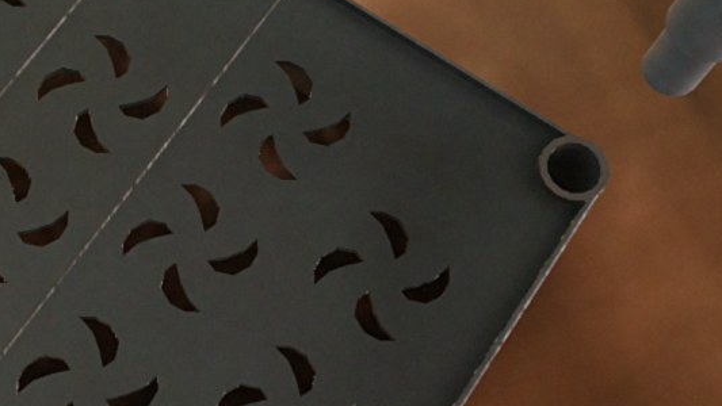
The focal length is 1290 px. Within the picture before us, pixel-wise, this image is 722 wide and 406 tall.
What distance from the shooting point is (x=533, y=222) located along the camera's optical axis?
312 millimetres

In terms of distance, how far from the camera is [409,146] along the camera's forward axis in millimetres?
314

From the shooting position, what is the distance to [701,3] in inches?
10.20

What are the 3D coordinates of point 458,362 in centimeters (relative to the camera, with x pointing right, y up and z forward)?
(2.2, -3.6, 29.6)

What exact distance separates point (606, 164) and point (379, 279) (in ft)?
0.201

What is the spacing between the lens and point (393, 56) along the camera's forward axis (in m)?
0.323

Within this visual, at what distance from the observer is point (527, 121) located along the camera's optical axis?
322 millimetres

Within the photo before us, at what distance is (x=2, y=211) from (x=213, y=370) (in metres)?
0.062

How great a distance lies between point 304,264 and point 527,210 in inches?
2.16

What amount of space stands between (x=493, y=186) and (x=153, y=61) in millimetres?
87

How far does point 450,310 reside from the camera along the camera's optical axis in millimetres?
300

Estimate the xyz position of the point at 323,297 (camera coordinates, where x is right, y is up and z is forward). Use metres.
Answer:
(-0.009, -0.021, 0.297)

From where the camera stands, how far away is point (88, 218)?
29.5 centimetres

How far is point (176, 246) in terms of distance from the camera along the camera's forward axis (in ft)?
0.970

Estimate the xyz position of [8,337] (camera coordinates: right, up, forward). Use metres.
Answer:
(-0.078, -0.030, 0.281)

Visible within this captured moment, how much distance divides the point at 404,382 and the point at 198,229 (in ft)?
0.192

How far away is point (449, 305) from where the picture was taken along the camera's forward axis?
30.1cm
